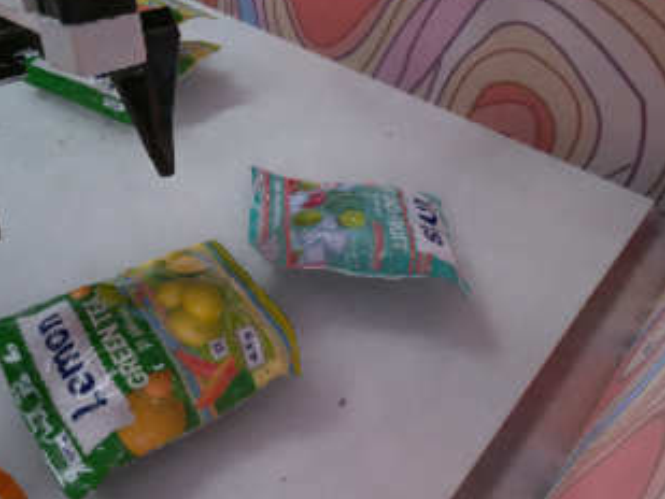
Question: Ranking the yellow-green snack bag at (100, 371) and the teal snack bag at (315, 239) by distance from the camera, which comes out farther?
Answer: The teal snack bag is deeper.

Question: I want to know how far the point at (416, 371) is from the camera. I need it in meters.
Answer: Somewhere near 0.389m.

Question: Quick one: depth of the point at (205, 164)? I need it in meters.
Answer: The point at (205, 164) sits about 0.524m away.

Question: which is nearer, the point at (435, 287) or the point at (16, 452)
Answer: The nearer one is the point at (16, 452).

